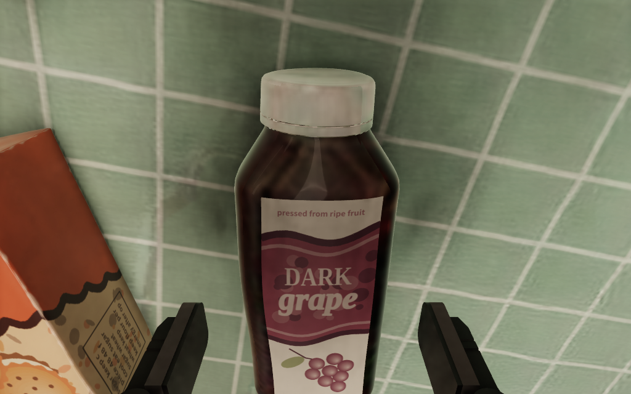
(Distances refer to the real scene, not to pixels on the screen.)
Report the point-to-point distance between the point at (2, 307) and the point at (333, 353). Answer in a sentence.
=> I get 13.0 cm.
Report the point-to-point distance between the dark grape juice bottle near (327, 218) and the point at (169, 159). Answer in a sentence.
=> I get 8.1 cm.
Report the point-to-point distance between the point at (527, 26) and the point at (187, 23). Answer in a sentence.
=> I get 13.0 cm.
